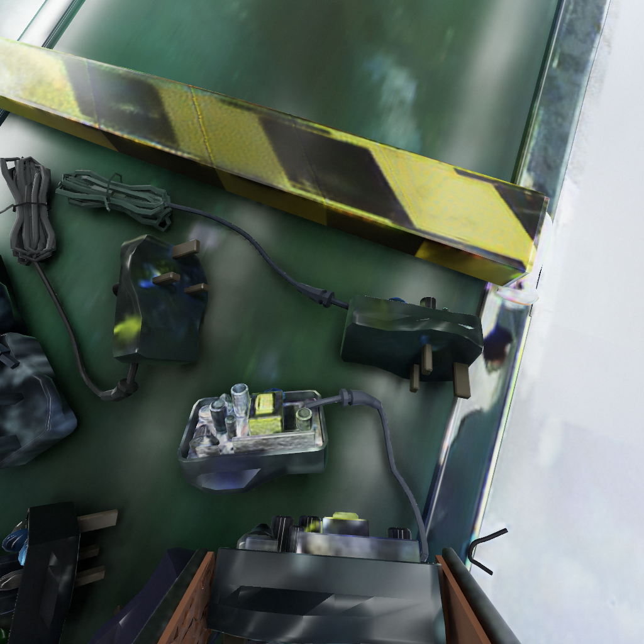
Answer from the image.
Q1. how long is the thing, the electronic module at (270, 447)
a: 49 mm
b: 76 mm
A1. b

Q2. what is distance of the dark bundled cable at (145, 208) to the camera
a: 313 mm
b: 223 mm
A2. b

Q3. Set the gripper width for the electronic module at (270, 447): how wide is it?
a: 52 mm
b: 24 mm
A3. a

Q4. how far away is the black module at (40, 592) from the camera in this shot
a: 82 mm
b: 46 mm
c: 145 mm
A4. c

